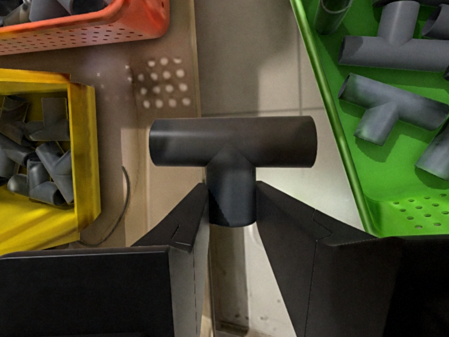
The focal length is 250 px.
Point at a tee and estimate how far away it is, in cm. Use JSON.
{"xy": [222, 153], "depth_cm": 9.6}
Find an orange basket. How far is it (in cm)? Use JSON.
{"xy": [128, 3], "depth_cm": 14.5}
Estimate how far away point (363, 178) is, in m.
0.23
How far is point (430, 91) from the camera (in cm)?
21.4
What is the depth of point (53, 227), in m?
0.22
